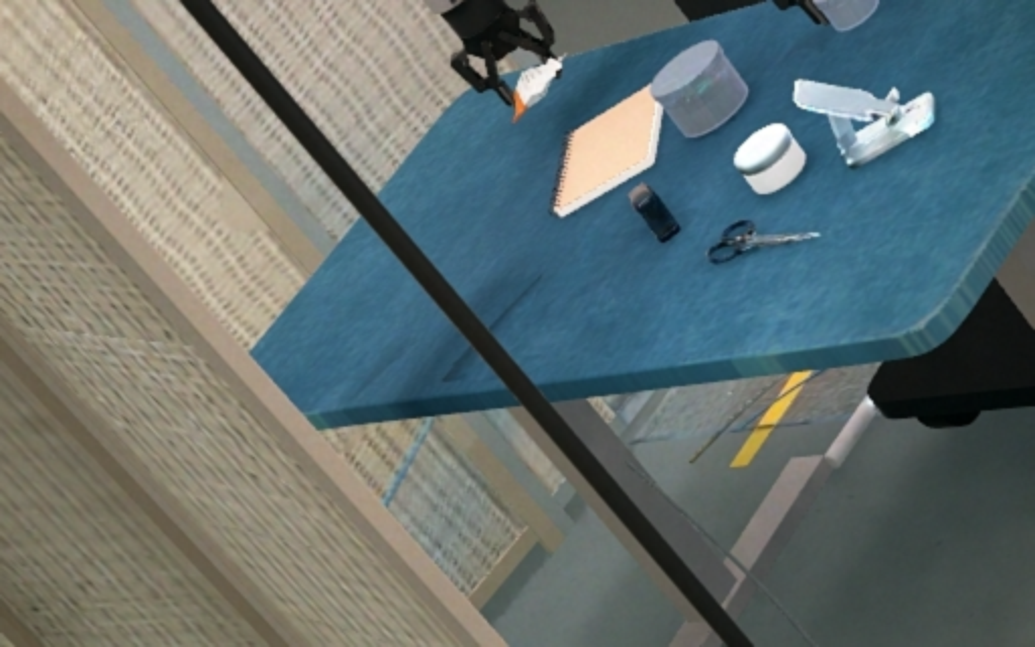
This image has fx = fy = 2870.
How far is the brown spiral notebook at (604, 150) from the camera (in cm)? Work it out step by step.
Actual span ~ 15.8 cm
Edge pixels: (554, 180), (660, 118)
Apparent span = sqrt((660 - 554)**2 + (180 - 118)**2) = 123 px
Depth = focal length * actual span / apparent span = 2870 * 15.8 / 123 = 368.7 cm
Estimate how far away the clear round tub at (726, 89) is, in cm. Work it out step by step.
Actual span ~ 9.4 cm
Edge pixels: (677, 125), (739, 76)
Apparent span = sqrt((739 - 677)**2 + (125 - 76)**2) = 79 px
Depth = focal length * actual span / apparent span = 2870 * 9.4 / 79 = 341.5 cm
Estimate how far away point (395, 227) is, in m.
2.17
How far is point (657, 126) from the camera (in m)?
3.52
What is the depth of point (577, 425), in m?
3.92
